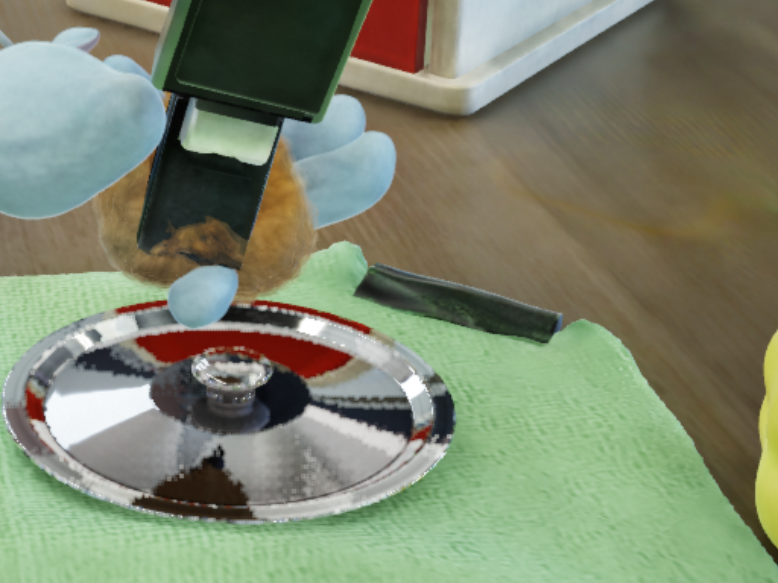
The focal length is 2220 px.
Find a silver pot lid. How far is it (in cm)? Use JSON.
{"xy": [298, 378], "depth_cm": 48.9}
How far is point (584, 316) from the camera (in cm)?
54.6
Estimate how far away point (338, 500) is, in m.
0.447
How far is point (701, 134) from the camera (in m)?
0.658
